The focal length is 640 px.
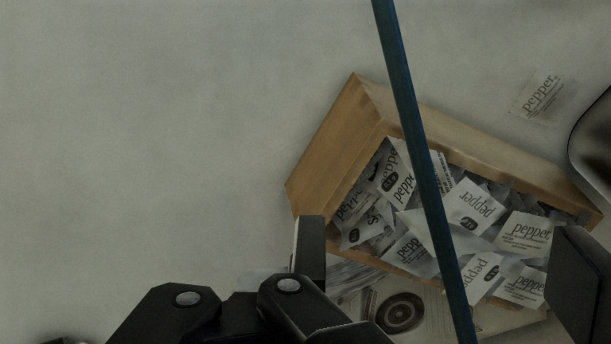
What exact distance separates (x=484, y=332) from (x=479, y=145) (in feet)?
0.66

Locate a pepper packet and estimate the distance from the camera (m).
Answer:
(478, 203), 0.358 m

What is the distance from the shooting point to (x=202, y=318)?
0.360ft

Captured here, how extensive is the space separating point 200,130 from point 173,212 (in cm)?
6.3

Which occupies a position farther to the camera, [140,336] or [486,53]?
[486,53]

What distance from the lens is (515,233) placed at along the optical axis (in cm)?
37.6

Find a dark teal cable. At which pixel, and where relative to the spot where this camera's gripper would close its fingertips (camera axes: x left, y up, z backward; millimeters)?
(437, 220), offset (-22, 0, -92)

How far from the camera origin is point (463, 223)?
36.4 cm

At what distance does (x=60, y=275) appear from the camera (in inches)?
16.81

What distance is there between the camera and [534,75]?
41.0 centimetres

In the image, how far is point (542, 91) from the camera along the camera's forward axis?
0.42m

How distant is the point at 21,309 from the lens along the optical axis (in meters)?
0.44

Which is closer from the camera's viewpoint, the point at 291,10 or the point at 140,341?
the point at 140,341

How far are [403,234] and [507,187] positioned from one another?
6.6cm

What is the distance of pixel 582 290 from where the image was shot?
145 mm

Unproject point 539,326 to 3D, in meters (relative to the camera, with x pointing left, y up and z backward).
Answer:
(-0.197, -0.129, -0.535)

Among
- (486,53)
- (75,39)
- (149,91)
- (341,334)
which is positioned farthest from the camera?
(486,53)

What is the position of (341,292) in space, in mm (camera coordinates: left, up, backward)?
(-27, -90, -479)

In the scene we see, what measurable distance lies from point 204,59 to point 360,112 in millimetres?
94
